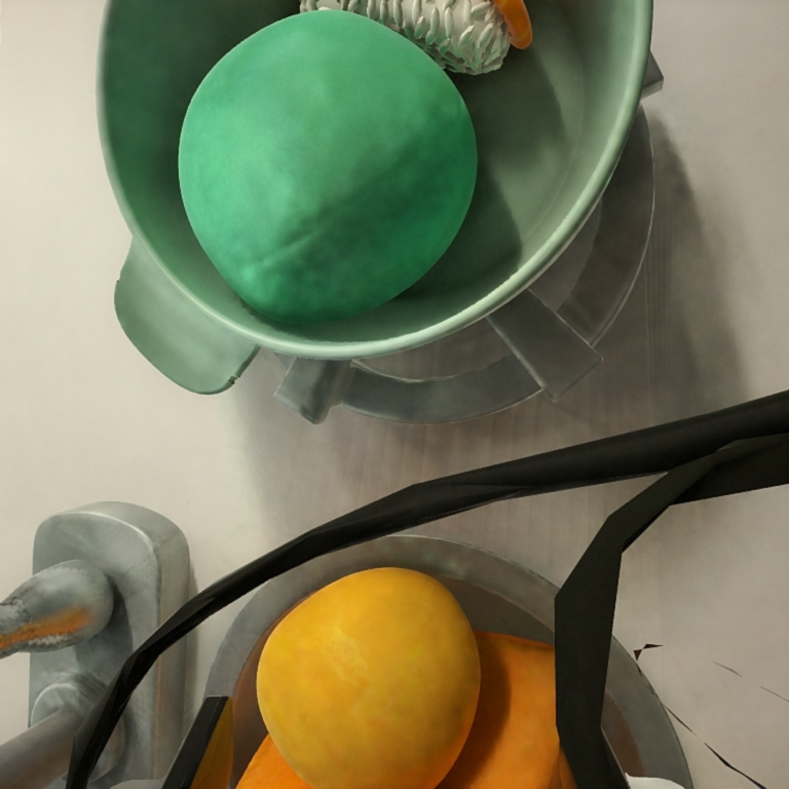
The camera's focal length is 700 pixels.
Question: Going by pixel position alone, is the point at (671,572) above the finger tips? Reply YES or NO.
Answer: YES

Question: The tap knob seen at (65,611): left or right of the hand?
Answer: Left

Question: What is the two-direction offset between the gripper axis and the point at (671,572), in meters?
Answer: Right: 0.077 meters / up: 0.031 meters

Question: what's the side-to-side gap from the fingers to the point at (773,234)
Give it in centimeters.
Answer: Right: 9.9 centimeters

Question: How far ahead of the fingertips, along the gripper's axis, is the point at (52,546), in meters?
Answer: 0.071 meters

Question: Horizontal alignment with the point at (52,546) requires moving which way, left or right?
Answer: Left

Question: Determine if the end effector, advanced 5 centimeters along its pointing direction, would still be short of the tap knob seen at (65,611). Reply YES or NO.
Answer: NO

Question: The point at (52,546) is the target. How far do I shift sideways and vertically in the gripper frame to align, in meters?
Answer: Left: 0.124 meters / up: 0.019 meters

